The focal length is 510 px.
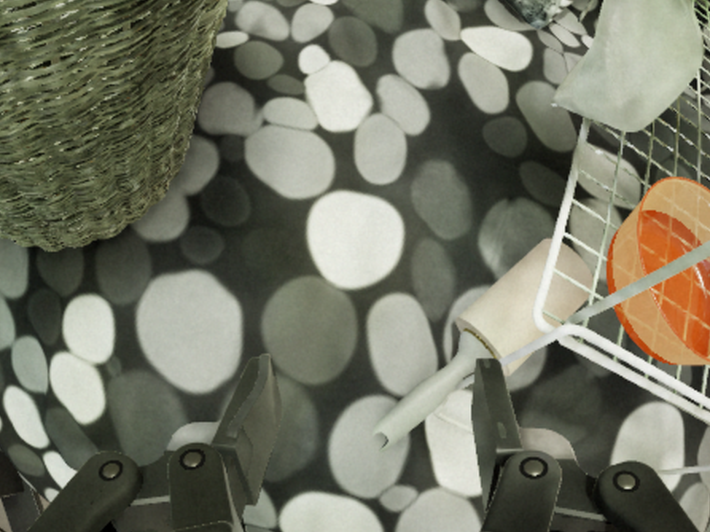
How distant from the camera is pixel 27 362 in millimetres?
356

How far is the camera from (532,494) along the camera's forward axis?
0.275 feet

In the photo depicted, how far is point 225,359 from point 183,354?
31mm

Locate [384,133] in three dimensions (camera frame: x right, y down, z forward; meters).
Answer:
(0.026, -0.121, 0.449)

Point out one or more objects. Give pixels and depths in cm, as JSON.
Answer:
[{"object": "wicker trash can", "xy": [72, 112], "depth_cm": 18.7}, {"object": "white wire rack", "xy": [551, 336], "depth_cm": 25.1}]

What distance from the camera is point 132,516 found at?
0.304 ft

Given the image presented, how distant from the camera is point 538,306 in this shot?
0.260 metres

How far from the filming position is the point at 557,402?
0.409 meters

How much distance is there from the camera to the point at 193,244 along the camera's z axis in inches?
14.41

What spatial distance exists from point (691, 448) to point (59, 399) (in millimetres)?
586

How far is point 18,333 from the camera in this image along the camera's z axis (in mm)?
350

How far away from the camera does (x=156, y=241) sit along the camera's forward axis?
14.10 inches

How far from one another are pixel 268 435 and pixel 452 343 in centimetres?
30.0

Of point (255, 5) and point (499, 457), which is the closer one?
point (499, 457)

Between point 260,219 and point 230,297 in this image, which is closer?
point 230,297

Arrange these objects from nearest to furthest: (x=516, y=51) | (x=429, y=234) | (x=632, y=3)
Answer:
1. (x=632, y=3)
2. (x=429, y=234)
3. (x=516, y=51)

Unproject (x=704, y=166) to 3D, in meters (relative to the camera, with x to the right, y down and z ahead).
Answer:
(0.457, -0.134, 0.548)
